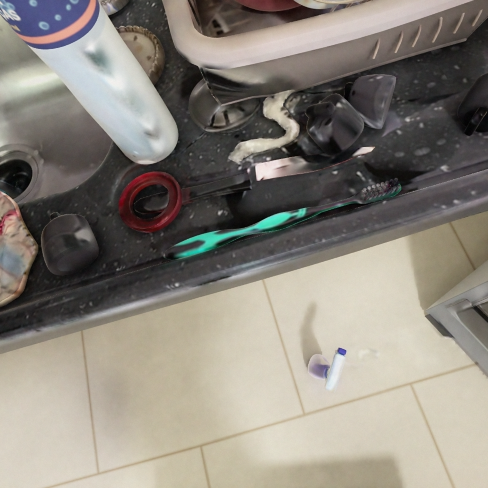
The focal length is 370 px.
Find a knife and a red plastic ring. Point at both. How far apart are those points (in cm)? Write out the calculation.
Knife: at (282, 169), depth ≈ 32.0 cm
Red plastic ring: at (141, 224), depth ≈ 31.6 cm
Gap in the image plane ≈ 13.1 cm
Depth gap = 32.0 - 31.6 = 0.4 cm
Total distance = √(gap in the image plane² + depth gap²) = √(13.1² + 0.4²) = 13.1 cm
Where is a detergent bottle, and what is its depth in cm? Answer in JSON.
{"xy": [139, 119], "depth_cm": 29.0}
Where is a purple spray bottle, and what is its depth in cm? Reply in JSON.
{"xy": [320, 362], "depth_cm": 91.9}
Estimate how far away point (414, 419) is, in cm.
101.1
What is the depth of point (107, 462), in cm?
107.8
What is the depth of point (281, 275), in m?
1.193
